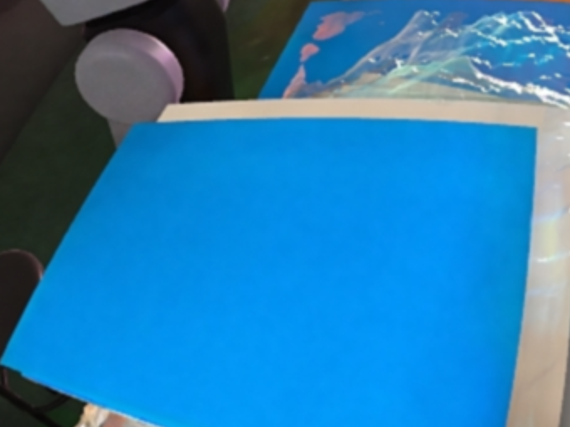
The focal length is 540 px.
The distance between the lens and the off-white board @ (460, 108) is 380 millimetres.
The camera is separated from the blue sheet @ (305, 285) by 324 millimetres.
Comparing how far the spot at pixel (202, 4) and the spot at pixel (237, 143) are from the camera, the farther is the spot at pixel (202, 4).
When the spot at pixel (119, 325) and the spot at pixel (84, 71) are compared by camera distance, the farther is the spot at pixel (84, 71).
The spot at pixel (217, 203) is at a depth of 392 millimetres.
